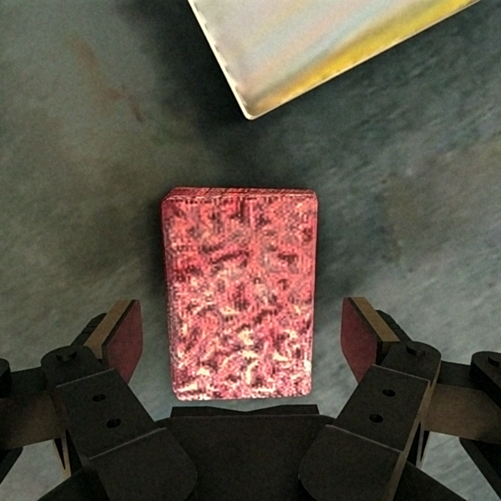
<question>From the wrist cam's point of view, where is the spot at pixel column 227, row 83 relative to the gripper's aim, horizontally and vertically (cm)? A rough figure will do. Leave out the unit. Positive means left and down.</question>
<answer>(0, -9)</answer>
<question>From the wrist cam's point of view, where is the spot at pixel column 325, row 375 relative to the gripper's aim, horizontally and vertically (cm)? A rough figure will do. Leave out the unit. Count left and down as positive.</question>
<answer>(-4, 4)</answer>
<question>From the wrist cam's point of view, where is the spot at pixel column 39, row 26 relative to the gripper's aim, horizontally and vertically (cm)? A rough figure will do. Leave out the unit. Positive means left and down.</question>
<answer>(7, -10)</answer>
<question>Looking at this wrist-camera photo, should the end effector go up or down to be pointed right at the card packet?</question>
<answer>up</answer>
